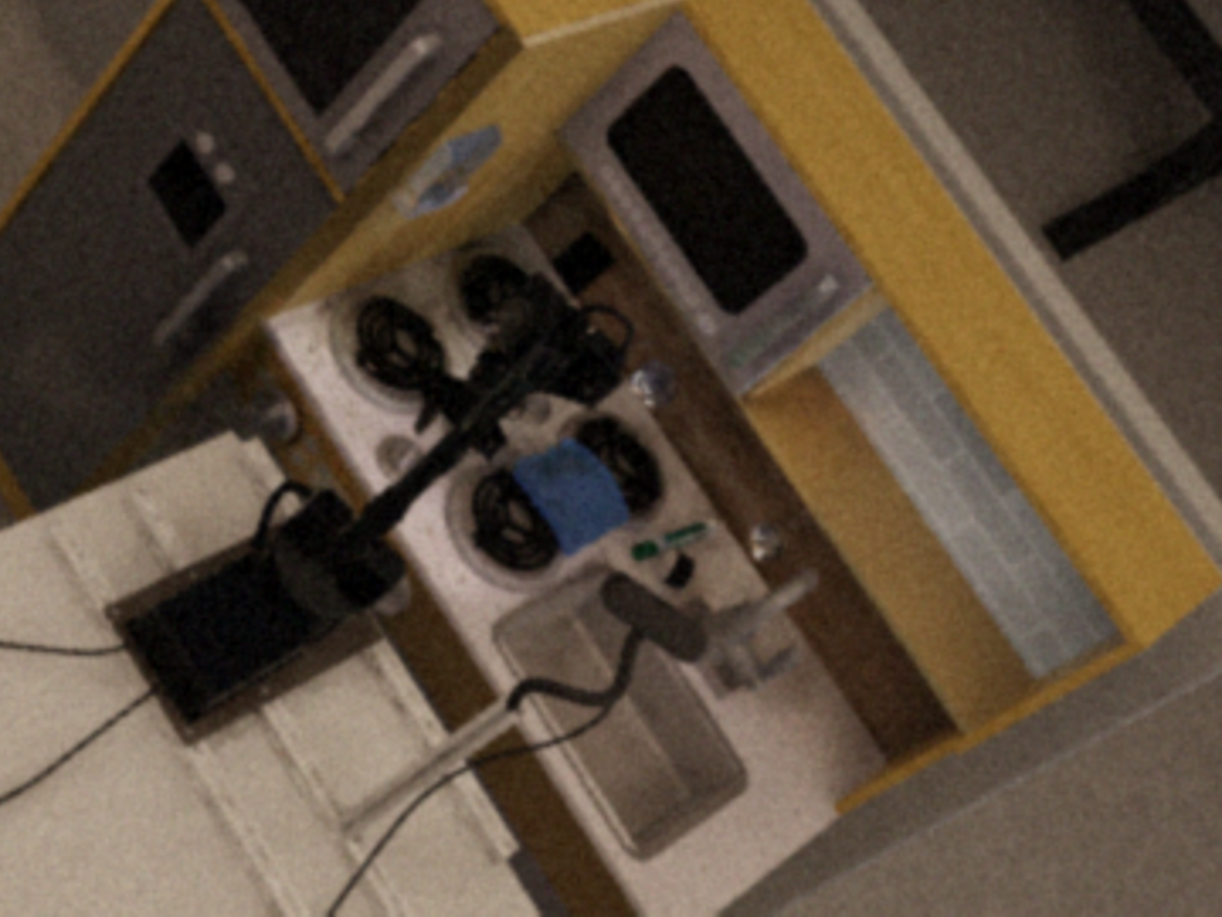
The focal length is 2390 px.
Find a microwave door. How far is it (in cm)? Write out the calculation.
Position in the image: (768, 242)
Endpoints: (618, 71), (807, 338)
Size in the image = √((807 - 618)² + (338 - 71)²) = 327 px
True size ≈ 30.2 cm
Distance from the camera = focal length · true size / size in the image = 2390 · 30.2 / 327 = 220.7 cm
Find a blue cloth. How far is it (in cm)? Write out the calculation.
Position in the image: (565, 477)
Endpoints: (546, 448), (602, 536)
Size in the image = √((602 - 546)² + (536 - 448)²) = 104 px
True size ≈ 10.2 cm
Distance from the camera = focal length · true size / size in the image = 2390 · 10.2 / 104 = 234.4 cm
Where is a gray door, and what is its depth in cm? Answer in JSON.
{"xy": [39, 310], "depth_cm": 250.8}
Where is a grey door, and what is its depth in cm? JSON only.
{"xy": [388, 35], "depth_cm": 206.7}
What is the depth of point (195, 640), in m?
1.893
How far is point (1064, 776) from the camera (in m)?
3.471
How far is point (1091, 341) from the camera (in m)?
2.246
